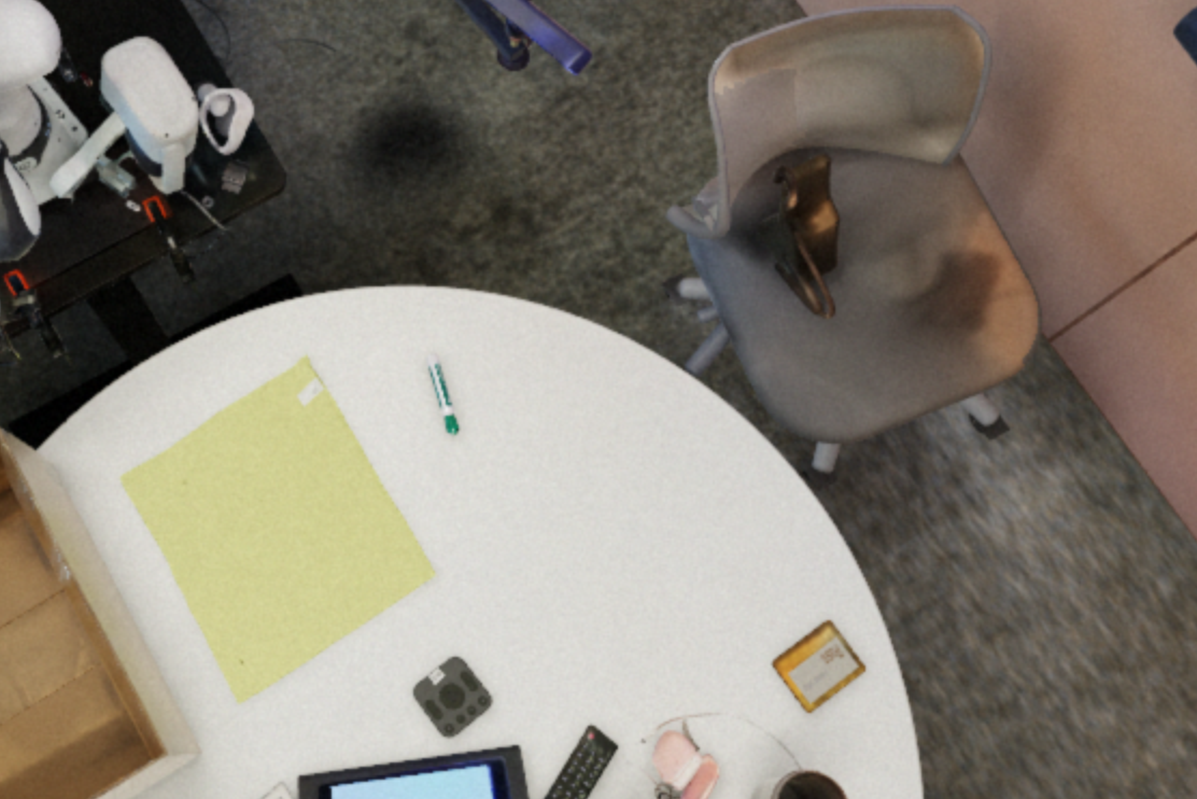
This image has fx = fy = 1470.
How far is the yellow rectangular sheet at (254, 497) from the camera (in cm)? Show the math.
Actual size ~ 36.1 cm
Edges: (208, 419), (338, 639)
Size in pixels = sqrt((338 - 208)**2 + (639 - 419)**2) = 256 px
Distance from the camera = focal length * actual size / size in pixels = 1470 * 36.1 / 256 = 207.3 cm
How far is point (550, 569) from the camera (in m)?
2.021
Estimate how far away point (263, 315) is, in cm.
215.1
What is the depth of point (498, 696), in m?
1.971
